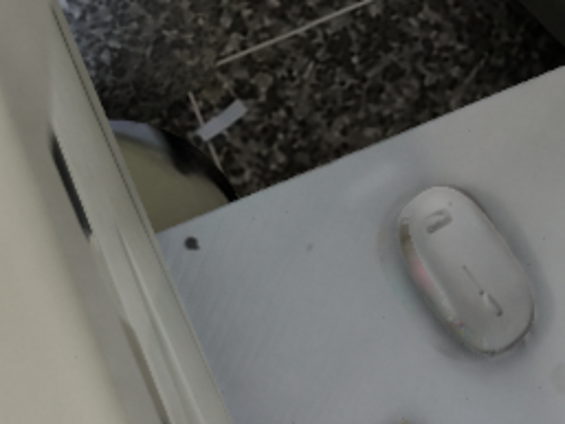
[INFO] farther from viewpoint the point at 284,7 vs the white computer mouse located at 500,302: The point at 284,7.
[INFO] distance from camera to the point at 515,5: 2.08 m.
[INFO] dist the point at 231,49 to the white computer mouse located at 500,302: 1.06 m.
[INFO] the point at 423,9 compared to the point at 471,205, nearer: The point at 471,205.
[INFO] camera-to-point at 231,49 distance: 2.11 m.
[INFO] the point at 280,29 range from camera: 2.11 m.
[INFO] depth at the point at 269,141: 2.09 m.
